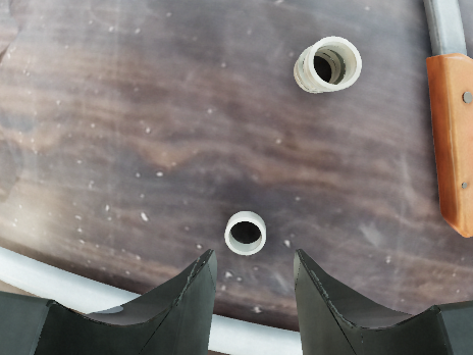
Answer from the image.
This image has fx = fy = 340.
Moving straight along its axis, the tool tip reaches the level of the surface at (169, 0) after 9.3 centimeters.
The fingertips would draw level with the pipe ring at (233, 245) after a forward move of 2.0 centimeters.
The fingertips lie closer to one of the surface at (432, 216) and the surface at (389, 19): the surface at (432, 216).
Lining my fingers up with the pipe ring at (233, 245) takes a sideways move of 1.2 centimeters to the left.
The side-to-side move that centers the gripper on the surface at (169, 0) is 4.4 centimeters to the left.
